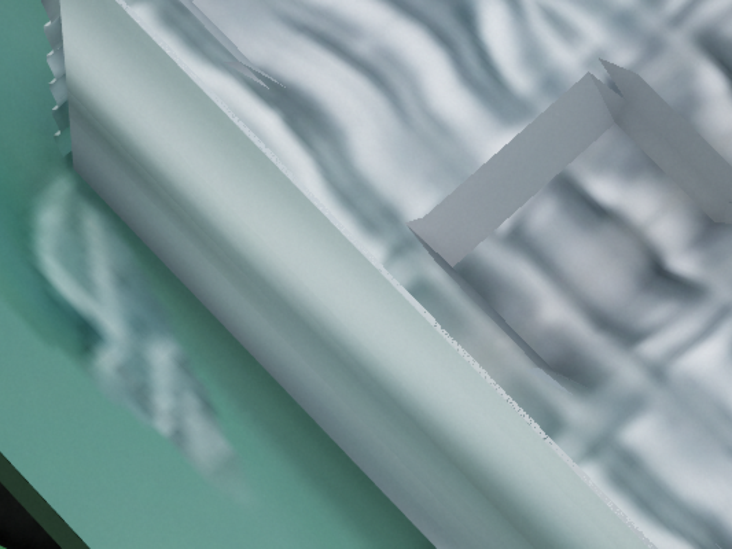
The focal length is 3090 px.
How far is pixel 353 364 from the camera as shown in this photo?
1.726ft

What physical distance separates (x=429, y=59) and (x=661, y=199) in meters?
0.043

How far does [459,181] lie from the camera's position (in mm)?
480

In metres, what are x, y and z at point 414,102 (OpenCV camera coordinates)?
(0.008, -0.027, 0.483)

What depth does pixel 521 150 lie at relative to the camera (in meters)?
0.484

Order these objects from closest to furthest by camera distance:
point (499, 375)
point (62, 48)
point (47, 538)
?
point (499, 375) → point (62, 48) → point (47, 538)

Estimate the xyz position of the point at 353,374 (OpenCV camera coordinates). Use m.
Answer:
(-0.002, 0.017, 0.531)

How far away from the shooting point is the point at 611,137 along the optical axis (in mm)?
492

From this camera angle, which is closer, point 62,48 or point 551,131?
point 551,131

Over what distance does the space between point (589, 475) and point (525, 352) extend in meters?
0.023

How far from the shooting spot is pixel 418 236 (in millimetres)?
478

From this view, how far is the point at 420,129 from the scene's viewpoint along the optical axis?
18.97 inches

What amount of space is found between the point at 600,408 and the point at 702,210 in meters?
0.040

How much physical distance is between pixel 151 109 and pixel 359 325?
0.050 meters

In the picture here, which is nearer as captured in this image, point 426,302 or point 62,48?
point 426,302

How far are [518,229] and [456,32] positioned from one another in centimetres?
3.3

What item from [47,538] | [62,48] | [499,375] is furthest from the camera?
[47,538]

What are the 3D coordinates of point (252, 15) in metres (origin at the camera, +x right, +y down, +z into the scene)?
(-0.018, -0.041, 0.494)

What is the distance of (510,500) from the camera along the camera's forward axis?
0.507 meters

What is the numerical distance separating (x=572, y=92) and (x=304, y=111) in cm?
4.2

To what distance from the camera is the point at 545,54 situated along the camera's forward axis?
1.598 ft

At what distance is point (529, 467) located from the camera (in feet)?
1.589

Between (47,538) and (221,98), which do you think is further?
(47,538)
